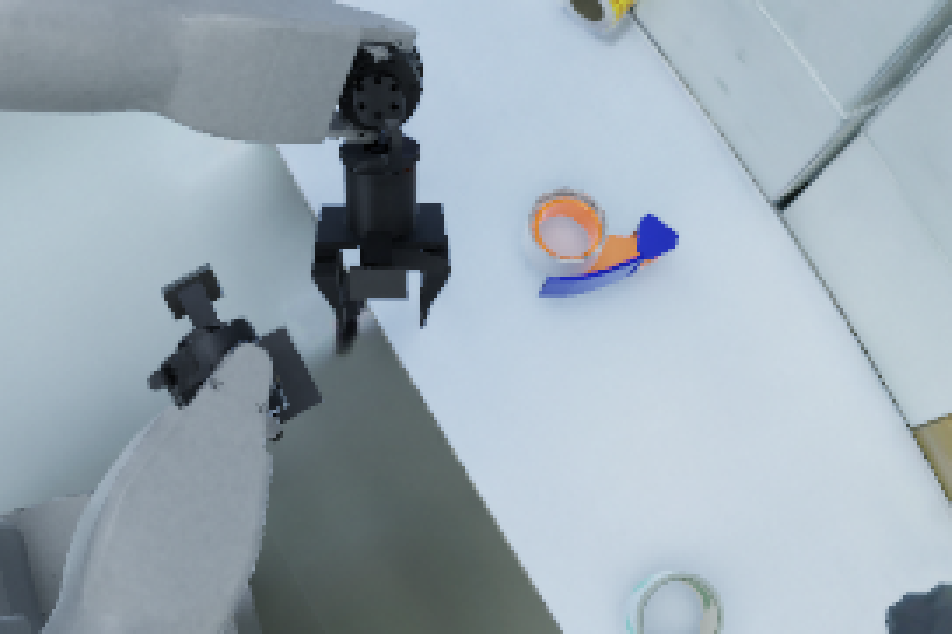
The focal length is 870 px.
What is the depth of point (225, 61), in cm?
51.4
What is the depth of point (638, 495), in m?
0.857
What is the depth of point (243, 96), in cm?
53.6
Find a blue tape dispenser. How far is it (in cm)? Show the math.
Position in the image: (663, 239)
Opposite edges: (555, 297), (668, 225)
Span in pixels = √((668 − 555)² + (297 − 225)²) = 134 px
True span ≈ 13.9 cm
Depth = focal length × true span / span in pixels = 870 × 13.9 / 134 = 90.2 cm
